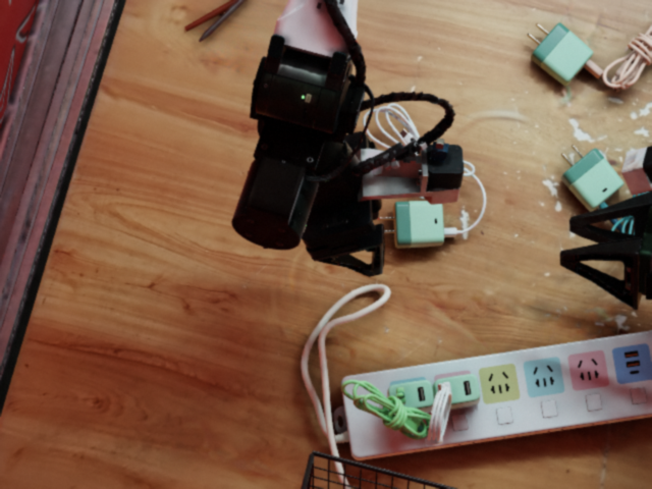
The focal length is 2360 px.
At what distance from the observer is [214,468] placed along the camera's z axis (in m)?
2.210

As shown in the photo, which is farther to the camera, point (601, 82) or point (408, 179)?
point (601, 82)

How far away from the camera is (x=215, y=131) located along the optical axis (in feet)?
7.433

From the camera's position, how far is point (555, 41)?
7.361 ft

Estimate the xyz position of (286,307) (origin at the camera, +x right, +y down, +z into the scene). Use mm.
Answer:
(-37, 59, 2235)

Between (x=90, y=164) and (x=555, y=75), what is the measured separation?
45.4cm

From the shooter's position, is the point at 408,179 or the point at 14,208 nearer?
the point at 408,179

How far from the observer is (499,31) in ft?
7.467

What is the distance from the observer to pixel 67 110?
230.6 cm

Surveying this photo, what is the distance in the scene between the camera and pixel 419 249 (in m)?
2.242

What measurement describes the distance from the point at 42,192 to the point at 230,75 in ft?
0.708

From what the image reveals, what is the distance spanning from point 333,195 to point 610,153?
355mm

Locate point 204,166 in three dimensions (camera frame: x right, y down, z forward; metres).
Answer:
(-0.117, -0.075, 2.260)

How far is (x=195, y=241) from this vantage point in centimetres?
224.8

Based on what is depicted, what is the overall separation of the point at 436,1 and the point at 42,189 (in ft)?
1.392

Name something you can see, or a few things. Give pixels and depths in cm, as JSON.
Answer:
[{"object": "white power cord", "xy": [364, 312], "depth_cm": 220.2}, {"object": "black wire basket", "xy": [310, 471], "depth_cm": 187.1}, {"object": "green plug", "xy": [408, 228], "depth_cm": 221.6}]

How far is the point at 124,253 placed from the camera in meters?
2.247
